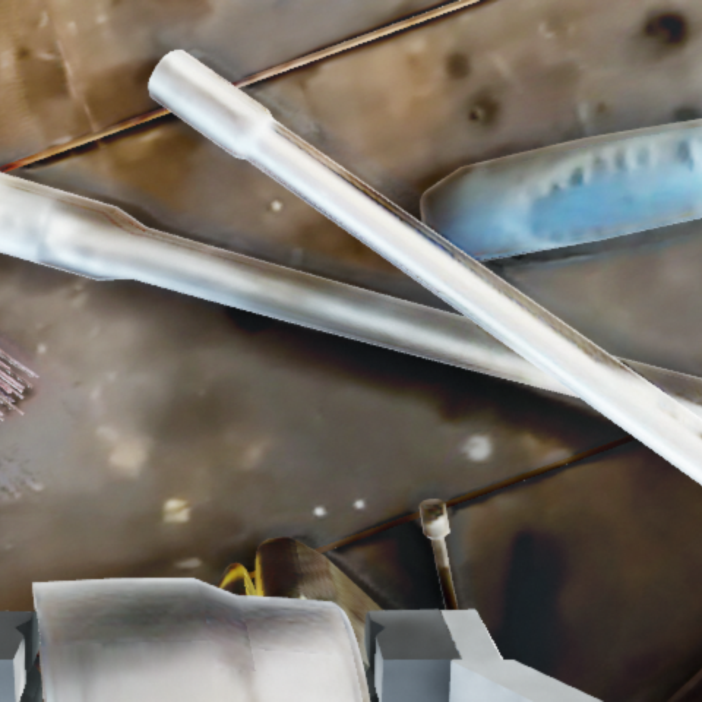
Project the fingertip-to-silver metal rod at [186, 97] vector onto the approach axis: how long is it? I need it in millimeters.
About 206 millimetres.
Project the fingertip-to-thin metal rod at [432, 521] vector onto the approach axis: how long is it? I need it in millimeters.
About 212 millimetres.
Is the gripper more to the left than the thin metal rod at [432, 521] is? (Y/N)
Y.
lateral offset of the silver metal rod at [186, 97] from the gripper fingers? I need it in millimeters.
Left by 10 millimetres.
